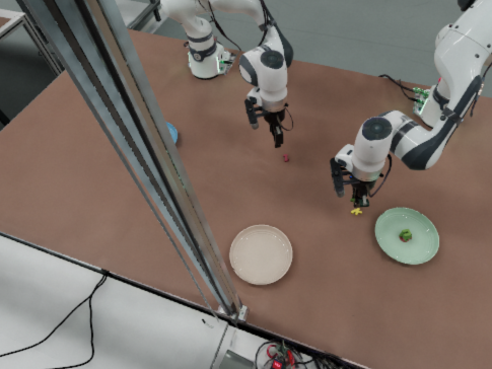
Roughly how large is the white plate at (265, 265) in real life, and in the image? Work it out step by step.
Actual size ≈ 19.9 cm
Opposite edges: (229, 254), (292, 254)
Apparent size = 292 - 229 = 63 px
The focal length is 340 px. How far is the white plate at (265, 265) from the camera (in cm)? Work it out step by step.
Depth = focal length × actual size / apparent size = 340 × 19.9 / 63 = 107.4 cm
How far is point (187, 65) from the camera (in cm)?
168.5
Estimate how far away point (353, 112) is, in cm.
146.4
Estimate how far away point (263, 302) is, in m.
1.02
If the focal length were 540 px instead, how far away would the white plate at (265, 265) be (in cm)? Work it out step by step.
Depth = focal length × actual size / apparent size = 540 × 19.9 / 63 = 170.6 cm
